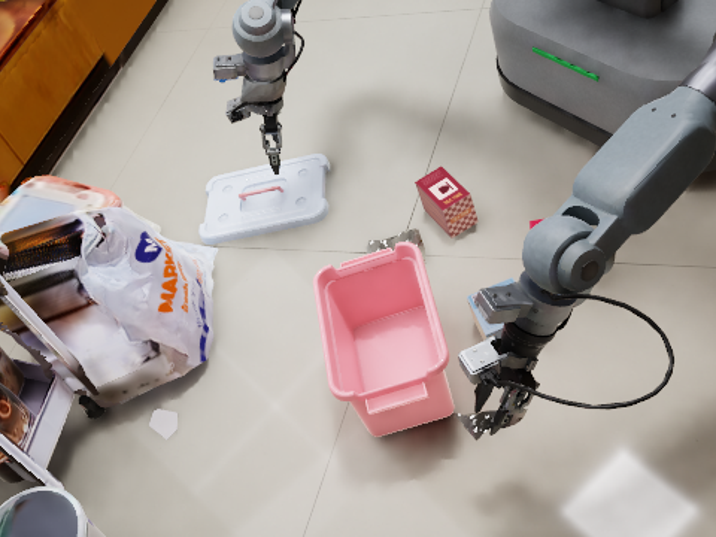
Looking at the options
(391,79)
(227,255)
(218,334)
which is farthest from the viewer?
(391,79)

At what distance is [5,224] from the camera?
1.847 meters

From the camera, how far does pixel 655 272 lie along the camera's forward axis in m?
1.490

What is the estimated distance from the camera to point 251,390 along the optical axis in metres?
1.578

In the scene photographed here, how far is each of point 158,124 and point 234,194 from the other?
1.382 feet

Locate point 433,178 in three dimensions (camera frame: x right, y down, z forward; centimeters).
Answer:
(14.3, -17.1, 167.8)

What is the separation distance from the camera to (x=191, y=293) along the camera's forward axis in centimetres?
167.3

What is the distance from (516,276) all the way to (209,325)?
0.585 m

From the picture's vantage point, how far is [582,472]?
1.301 meters

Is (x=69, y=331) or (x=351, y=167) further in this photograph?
(x=351, y=167)

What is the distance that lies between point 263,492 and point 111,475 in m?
0.300

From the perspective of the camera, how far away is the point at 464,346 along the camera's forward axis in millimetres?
1505

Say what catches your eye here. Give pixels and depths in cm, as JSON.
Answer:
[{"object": "pink plastic bin", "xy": [387, 342], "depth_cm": 155.5}, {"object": "dark red box", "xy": [449, 211], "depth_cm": 162.4}, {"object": "white plastic lid", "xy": [293, 202], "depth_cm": 184.0}]

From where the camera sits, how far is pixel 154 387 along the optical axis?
1601 mm

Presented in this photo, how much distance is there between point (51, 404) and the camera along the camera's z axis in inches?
59.38

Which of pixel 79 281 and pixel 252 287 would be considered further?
pixel 252 287

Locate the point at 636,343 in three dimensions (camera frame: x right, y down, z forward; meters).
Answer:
(0.445, 0.121, 1.413)

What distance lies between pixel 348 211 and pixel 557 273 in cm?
81.8
